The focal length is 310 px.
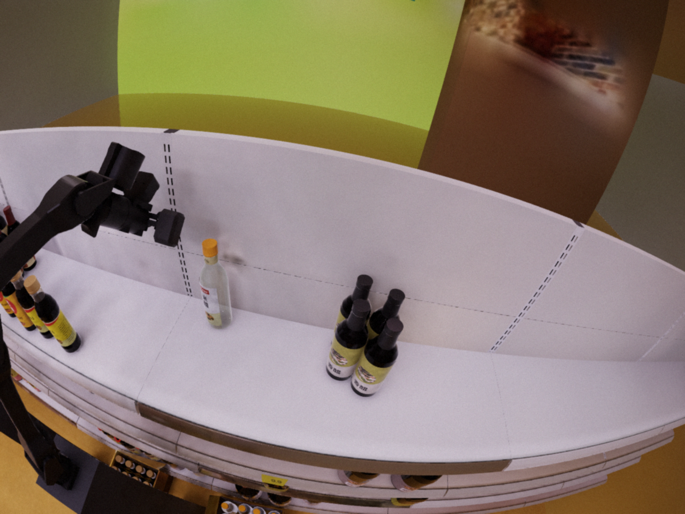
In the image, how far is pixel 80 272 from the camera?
29.20 inches

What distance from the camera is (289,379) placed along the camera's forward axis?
66.5cm

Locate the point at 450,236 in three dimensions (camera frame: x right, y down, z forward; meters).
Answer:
(0.218, -0.041, 0.589)

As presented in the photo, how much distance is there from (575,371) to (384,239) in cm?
86.2

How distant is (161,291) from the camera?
30.59 inches

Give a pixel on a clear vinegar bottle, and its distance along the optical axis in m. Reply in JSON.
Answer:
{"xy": [219, 292], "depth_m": 0.649}

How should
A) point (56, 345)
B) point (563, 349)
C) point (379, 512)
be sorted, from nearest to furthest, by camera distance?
point (56, 345), point (563, 349), point (379, 512)

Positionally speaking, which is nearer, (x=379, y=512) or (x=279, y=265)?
(x=279, y=265)

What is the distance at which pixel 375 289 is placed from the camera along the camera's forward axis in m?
0.697

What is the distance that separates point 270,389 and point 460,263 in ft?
1.663

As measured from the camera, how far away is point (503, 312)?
27.92 inches

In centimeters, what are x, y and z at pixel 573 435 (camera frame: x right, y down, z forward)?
(67.5, 52.0, 60.4)

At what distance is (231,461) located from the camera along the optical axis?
0.752 meters

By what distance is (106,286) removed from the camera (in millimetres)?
734

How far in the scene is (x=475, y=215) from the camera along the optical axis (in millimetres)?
553

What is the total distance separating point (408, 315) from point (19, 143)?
49.66 inches

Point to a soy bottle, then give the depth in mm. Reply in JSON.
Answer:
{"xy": [44, 300], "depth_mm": 445}

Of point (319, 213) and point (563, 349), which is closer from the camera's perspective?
point (319, 213)

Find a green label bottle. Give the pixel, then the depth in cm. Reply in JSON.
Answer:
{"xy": [373, 373], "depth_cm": 58.8}

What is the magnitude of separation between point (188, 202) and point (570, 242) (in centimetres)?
85.6
